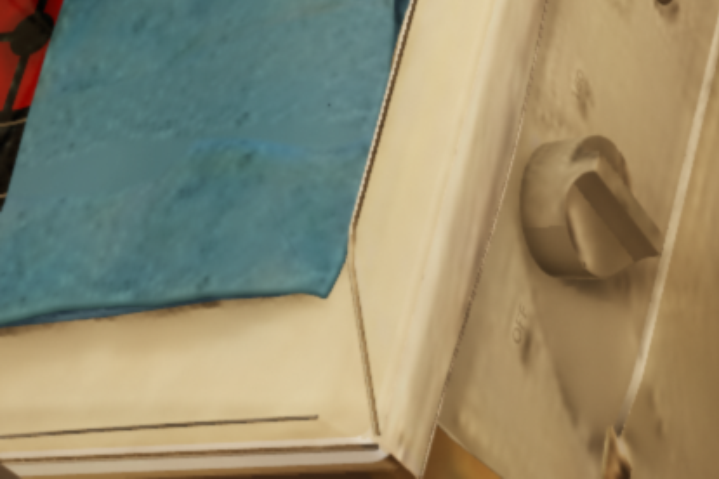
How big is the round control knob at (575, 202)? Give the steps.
Physical span ≈ 4.0 cm
Opposite edges: (546, 142), (612, 275)
Span in pixels = sqrt((612 - 546)^2 + (275 - 142)^2) = 148 px
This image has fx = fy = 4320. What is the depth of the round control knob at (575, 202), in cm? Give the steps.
Distance from the camera = focal length * physical span / span in pixels = 4320 * 4.0 / 148 = 116.8 cm
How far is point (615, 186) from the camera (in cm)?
113.6
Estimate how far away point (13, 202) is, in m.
1.151
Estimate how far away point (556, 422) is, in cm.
114.6
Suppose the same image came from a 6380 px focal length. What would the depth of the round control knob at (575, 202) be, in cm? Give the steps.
Distance from the camera = focal length * physical span / span in pixels = 6380 * 4.0 / 148 = 172.4 cm
